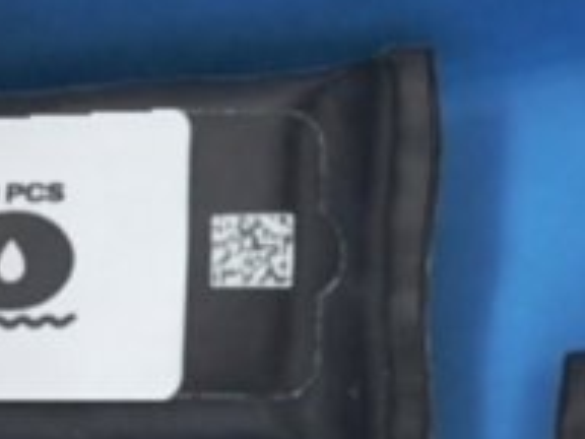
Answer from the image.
Query: please estimate depth for the black package @ [166, 248]
Result: 24.3 cm.
Query: What distance is there between the spot at pixel [74, 178] and the black package @ [166, 248]?
Result: 2.2 cm.
Query: Does the camera see the spot at pixel [467, 65] from a shorter distance than the spot at pixel [571, 382]?
Result: No.
Query: Compute the depth of the spot at pixel [74, 178] in camera coordinates.
Result: 25.0 cm.
Query: What's the distance to the spot at pixel [403, 385] from the camera position?
Result: 23.8 cm.
Query: So how far away from us is the spot at pixel [25, 102] in this picture?
Result: 25.9 cm.
